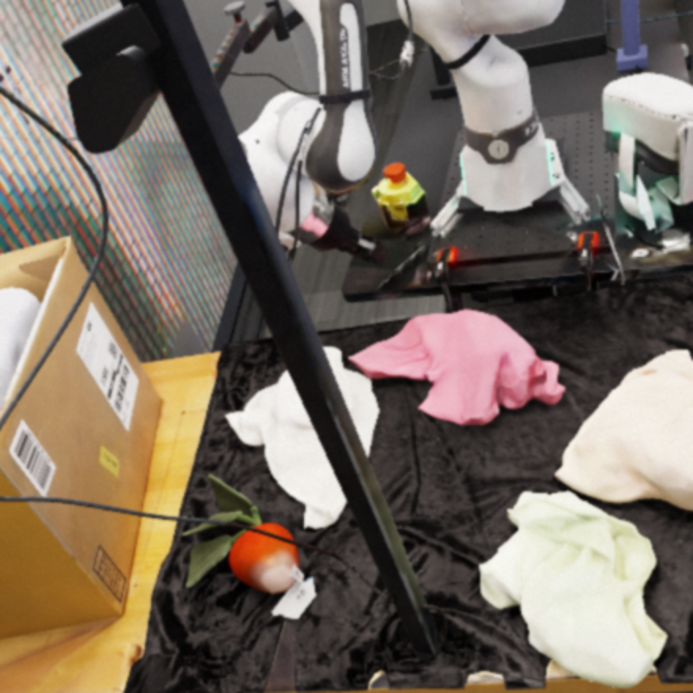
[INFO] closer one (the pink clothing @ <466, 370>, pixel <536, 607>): pixel <536, 607>
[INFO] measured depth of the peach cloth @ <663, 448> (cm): 87.4
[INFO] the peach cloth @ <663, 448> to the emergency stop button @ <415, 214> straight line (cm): 69.7
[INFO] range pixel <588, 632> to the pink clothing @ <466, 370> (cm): 40.4
